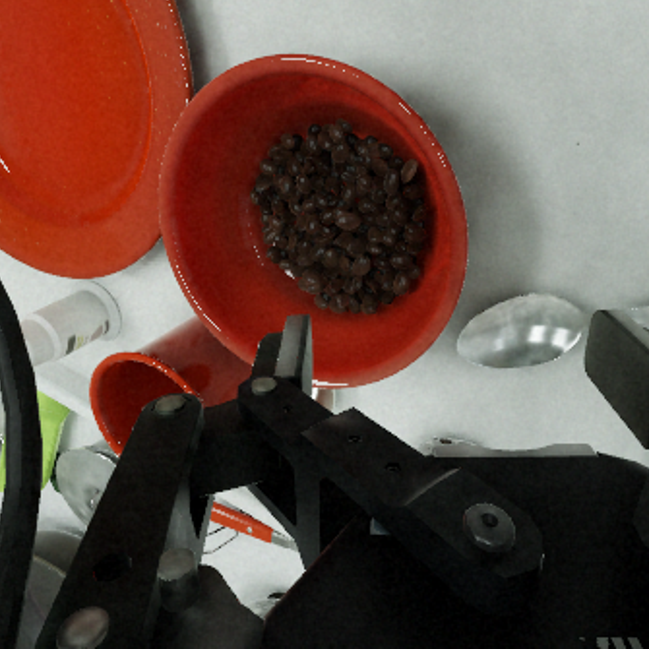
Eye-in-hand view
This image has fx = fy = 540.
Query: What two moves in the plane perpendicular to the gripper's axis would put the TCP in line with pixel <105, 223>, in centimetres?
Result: left by 18.8 cm, down by 1.9 cm
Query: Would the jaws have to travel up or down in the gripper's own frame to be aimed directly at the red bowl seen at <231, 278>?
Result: down
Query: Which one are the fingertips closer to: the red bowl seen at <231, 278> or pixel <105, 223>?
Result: the red bowl seen at <231, 278>
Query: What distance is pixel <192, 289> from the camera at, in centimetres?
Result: 29.8 cm
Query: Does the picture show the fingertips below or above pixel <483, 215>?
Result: below
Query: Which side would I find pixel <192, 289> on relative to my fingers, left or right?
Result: left
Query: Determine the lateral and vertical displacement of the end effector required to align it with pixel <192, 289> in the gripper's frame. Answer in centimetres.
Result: left by 11.4 cm, down by 3.7 cm
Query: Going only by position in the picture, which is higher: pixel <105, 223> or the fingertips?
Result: pixel <105, 223>
